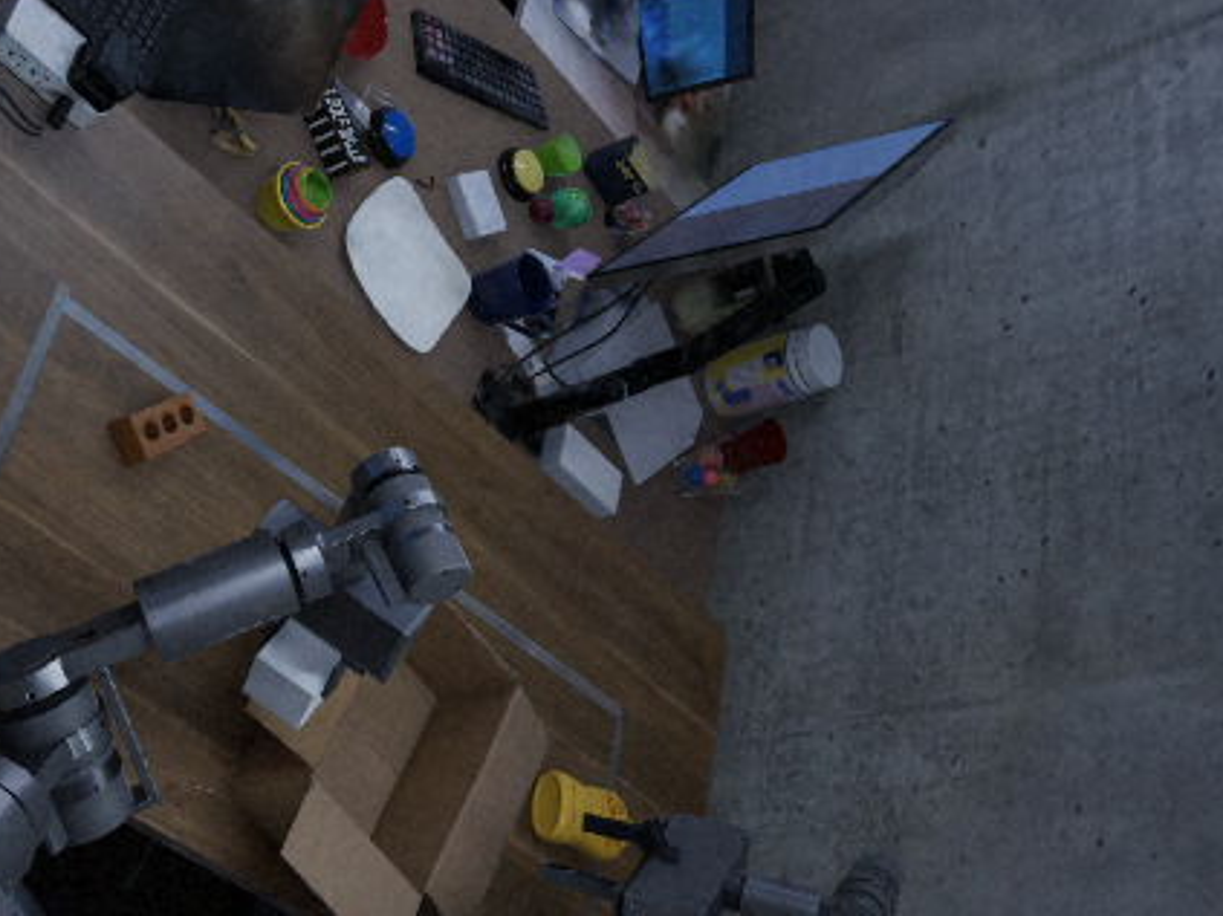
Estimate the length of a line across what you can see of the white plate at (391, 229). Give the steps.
True size ≈ 20.9 cm
Edges: (364, 202), (447, 328)
Size in the image = sqrt((447 - 364)^2 + (328 - 202)^2) = 151 px
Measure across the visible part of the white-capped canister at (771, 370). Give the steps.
True size ≈ 23.3 cm
Edges: (705, 390), (841, 351)
Size in the image = sqrt((841 - 705)^2 + (390 - 351)^2) = 141 px
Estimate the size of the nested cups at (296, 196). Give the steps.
True size ≈ 9.3 cm
Edges: (258, 196), (332, 196)
Size in the image = 332 - 258 = 74 px
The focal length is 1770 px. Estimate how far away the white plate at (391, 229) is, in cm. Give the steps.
Depth = focal length * true size / size in the image = 1770 * 20.9 / 151 = 245.0 cm
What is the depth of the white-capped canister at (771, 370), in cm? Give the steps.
Depth = focal length * true size / size in the image = 1770 * 23.3 / 141 = 292.5 cm
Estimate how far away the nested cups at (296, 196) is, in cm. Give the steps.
Depth = focal length * true size / size in the image = 1770 * 9.3 / 74 = 222.4 cm
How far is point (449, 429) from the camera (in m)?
2.344
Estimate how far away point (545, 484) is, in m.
2.482
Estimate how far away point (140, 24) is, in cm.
212.7
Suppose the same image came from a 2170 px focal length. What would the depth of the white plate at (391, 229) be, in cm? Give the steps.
Depth = focal length * true size / size in the image = 2170 * 20.9 / 151 = 300.4 cm
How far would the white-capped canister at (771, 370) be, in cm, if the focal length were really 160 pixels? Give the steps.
Depth = focal length * true size / size in the image = 160 * 23.3 / 141 = 26.4 cm
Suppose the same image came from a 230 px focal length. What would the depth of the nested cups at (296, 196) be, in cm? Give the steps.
Depth = focal length * true size / size in the image = 230 * 9.3 / 74 = 28.9 cm
